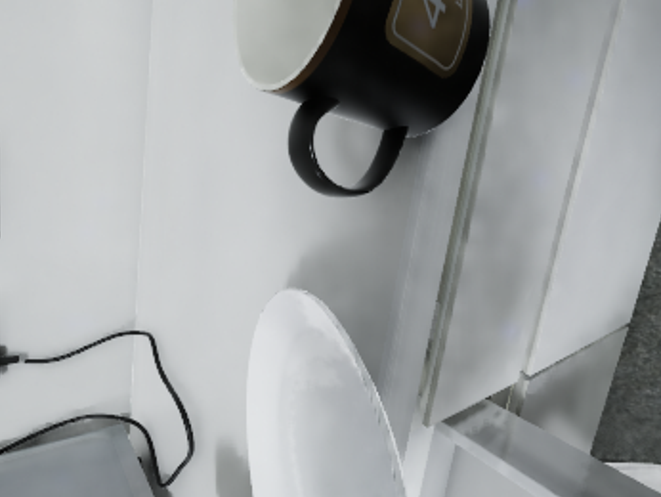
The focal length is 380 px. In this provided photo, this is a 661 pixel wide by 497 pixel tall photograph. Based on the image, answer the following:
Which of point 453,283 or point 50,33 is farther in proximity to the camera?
point 50,33

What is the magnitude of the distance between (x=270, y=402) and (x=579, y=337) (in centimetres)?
46.0

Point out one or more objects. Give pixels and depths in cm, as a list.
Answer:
- white plate [295, 369]: 23.2 cm
- black mug [402, 35]: 14.9 cm

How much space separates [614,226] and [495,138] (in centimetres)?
36.3

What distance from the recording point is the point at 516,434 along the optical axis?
0.327m

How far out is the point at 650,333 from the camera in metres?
0.765

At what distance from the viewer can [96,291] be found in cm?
66.1

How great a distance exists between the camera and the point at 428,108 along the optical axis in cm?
18.5

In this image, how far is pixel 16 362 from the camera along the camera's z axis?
60.8 centimetres

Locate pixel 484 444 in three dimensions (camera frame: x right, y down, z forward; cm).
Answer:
(13.9, 17.6, 31.0)

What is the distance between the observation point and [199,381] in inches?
18.66

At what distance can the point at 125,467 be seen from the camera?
593 mm

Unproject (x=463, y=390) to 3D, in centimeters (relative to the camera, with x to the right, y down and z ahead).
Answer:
(11.5, 12.2, 30.0)

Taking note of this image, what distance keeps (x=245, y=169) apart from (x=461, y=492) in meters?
0.419

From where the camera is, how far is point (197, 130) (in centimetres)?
48.5

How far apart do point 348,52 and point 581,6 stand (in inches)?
10.62

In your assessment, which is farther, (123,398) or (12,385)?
(123,398)

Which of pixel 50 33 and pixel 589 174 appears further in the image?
pixel 50 33
